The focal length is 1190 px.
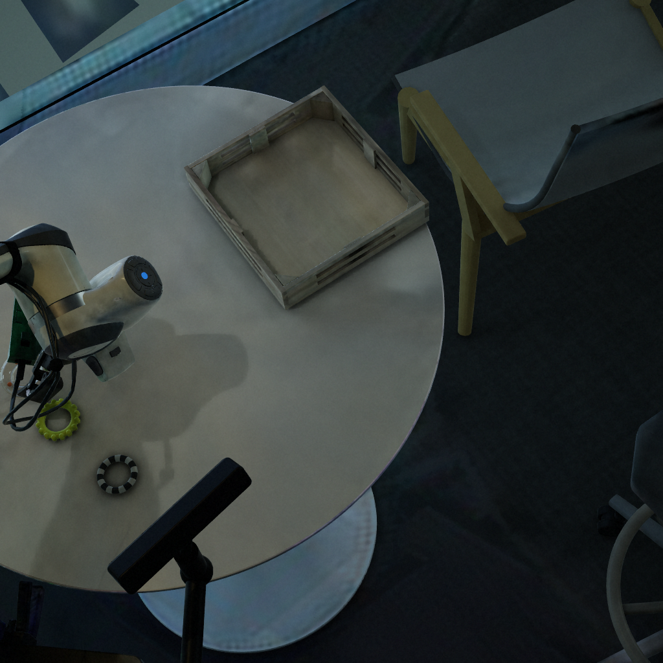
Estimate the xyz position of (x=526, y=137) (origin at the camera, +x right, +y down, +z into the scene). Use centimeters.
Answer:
(47.0, -46.9, 286.6)

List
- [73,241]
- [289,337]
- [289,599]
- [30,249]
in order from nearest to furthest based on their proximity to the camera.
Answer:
[30,249] < [289,337] < [73,241] < [289,599]

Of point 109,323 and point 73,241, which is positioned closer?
point 109,323

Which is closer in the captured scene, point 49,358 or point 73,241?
point 49,358

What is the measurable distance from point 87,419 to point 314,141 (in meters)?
0.611

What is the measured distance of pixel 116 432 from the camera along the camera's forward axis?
1.792 metres

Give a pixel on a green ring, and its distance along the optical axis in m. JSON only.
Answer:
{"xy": [74, 420], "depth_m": 1.796}

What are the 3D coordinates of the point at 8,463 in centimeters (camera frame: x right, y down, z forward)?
(-48.5, 19.8, 178.3)

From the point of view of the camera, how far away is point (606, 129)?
6.738 feet

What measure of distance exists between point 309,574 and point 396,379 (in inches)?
42.20

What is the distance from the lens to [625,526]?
2456 mm

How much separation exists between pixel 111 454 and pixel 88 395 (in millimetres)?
109

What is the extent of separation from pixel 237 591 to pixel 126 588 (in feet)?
5.072

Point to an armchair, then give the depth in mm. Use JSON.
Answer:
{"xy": [544, 85], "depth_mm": 2919}

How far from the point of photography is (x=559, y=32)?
9.717 ft

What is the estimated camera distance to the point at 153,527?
1251 millimetres

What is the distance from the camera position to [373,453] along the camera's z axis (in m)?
1.741

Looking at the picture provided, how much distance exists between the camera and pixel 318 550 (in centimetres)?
276.4

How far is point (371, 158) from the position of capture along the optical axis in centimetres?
196.3

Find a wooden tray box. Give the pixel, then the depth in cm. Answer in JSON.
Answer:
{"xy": [309, 202], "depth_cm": 195.9}
